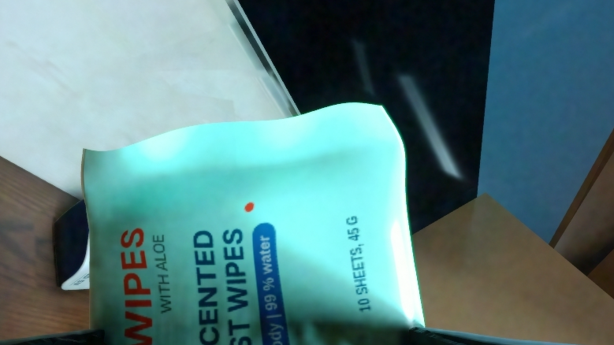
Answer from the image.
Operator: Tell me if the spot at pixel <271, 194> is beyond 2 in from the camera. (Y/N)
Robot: Y
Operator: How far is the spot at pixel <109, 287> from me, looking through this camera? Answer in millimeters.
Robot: 57
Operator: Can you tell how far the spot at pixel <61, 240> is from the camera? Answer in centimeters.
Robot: 33.9
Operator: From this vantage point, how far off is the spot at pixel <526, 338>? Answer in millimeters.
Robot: 777
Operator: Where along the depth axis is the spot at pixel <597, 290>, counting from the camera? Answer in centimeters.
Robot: 78.3
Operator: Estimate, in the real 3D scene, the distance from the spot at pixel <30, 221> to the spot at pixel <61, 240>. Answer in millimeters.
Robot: 49
